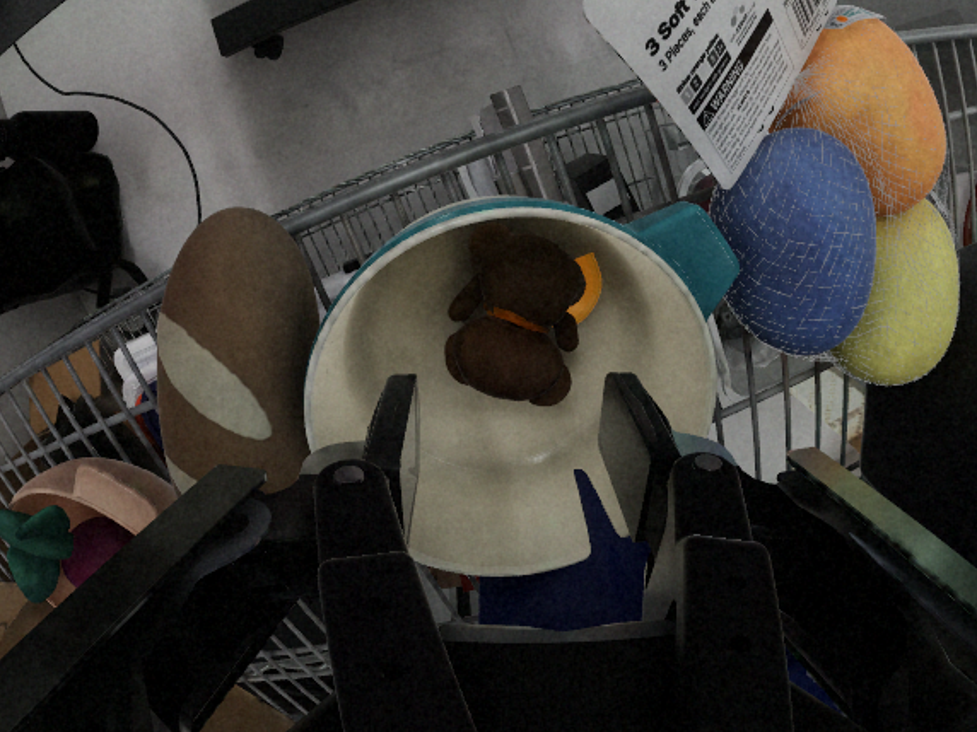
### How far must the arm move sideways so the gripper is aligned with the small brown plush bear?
Close to 11 mm right.

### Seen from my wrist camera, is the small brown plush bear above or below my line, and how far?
Shift 22 mm up to line up.

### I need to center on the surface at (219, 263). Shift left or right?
The answer is left.

